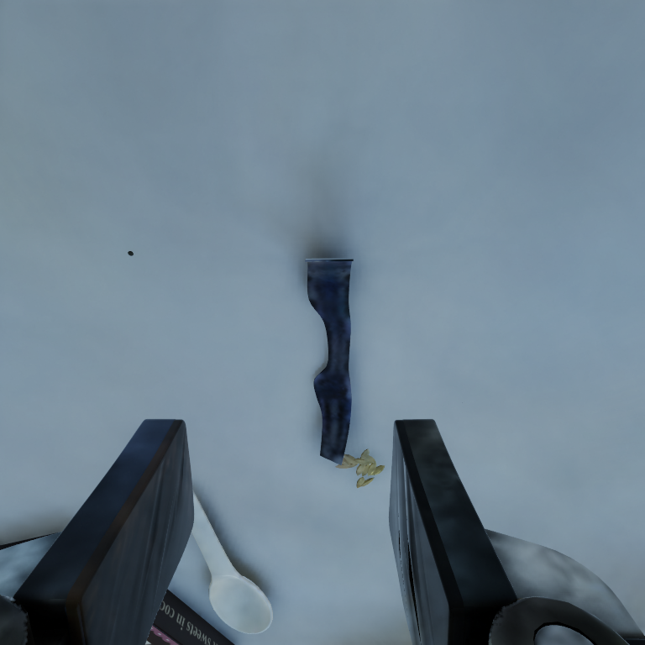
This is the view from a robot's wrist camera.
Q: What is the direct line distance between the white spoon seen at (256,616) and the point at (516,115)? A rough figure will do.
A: Measured point to point, the white spoon seen at (256,616) and the point at (516,115) are 28 cm apart.
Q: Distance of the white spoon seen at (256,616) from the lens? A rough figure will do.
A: The distance between the lens and the white spoon seen at (256,616) is 26 cm.
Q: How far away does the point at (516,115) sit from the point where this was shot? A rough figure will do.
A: Measured from the camera, the point at (516,115) is 11 cm away.
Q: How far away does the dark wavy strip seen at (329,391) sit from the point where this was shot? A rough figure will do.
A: In this image, the depth of the dark wavy strip seen at (329,391) is roughly 16 cm.
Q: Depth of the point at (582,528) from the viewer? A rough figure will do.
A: Along the camera's viewing axis, the point at (582,528) is 21 cm out.
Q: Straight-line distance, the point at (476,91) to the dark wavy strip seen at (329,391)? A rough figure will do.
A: A string stretched from the point at (476,91) to the dark wavy strip seen at (329,391) would measure 10 cm.
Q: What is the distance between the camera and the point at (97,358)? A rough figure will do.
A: The depth of the point at (97,358) is 16 cm.
